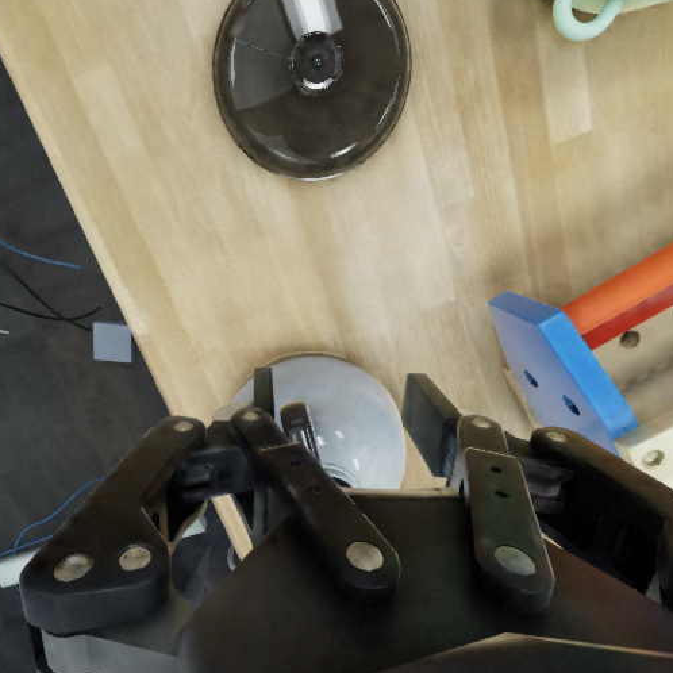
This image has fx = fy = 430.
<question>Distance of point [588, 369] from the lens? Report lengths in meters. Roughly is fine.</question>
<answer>0.25m</answer>
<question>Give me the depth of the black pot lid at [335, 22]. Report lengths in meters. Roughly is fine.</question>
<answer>0.25m</answer>
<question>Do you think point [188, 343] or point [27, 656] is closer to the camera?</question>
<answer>point [188, 343]</answer>
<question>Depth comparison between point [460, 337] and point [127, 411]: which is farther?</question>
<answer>point [127, 411]</answer>
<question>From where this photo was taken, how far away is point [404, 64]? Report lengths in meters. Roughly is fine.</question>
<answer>0.27m</answer>
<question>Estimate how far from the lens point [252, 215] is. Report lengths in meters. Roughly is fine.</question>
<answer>0.29m</answer>
